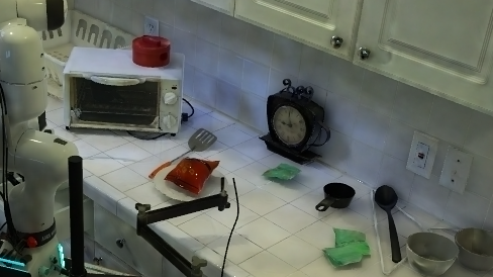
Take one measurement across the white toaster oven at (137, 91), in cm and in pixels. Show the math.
True span ~ 37.0 cm
Edges: (62, 87), (182, 94)
Span in pixels = sqrt((182 - 62)**2 + (94 - 87)**2) = 120 px
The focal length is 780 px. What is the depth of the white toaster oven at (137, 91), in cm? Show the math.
Depth = focal length * true span / span in pixels = 780 * 37.0 / 120 = 240.5 cm
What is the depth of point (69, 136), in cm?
246.9
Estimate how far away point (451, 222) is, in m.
2.13
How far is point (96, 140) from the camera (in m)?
2.46
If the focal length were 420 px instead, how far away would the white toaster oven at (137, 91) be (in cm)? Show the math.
Depth = focal length * true span / span in pixels = 420 * 37.0 / 120 = 129.5 cm
